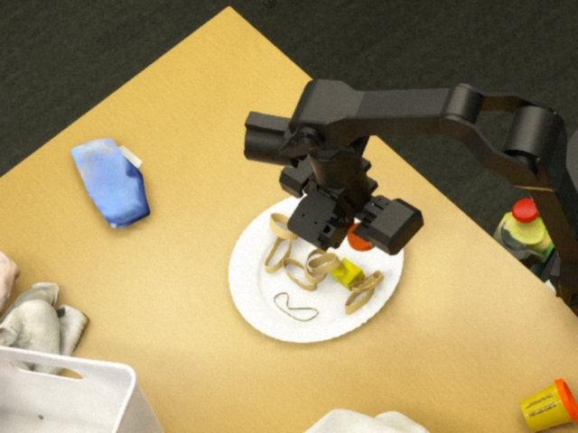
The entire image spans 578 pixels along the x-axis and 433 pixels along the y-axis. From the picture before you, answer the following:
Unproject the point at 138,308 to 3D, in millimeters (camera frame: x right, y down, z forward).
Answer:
(-192, 117, 2638)

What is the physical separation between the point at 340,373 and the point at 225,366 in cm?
14.9

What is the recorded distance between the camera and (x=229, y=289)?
261.8cm

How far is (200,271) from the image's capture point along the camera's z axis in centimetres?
264.7

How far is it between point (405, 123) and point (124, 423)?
482 mm

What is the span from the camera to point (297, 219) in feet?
7.960

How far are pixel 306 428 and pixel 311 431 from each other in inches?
6.46

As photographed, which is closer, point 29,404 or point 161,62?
point 29,404

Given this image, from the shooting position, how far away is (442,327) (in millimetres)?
2502

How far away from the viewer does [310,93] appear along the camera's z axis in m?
2.318

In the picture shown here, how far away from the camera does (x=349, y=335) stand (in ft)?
8.304

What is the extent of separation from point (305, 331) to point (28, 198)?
0.484m

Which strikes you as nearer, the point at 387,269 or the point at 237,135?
the point at 387,269

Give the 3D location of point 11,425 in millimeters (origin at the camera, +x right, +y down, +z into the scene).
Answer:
(-348, 262, 2582)

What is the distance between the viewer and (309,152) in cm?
233.3

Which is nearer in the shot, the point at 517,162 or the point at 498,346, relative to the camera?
the point at 517,162

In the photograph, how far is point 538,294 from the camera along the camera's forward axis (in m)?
2.493
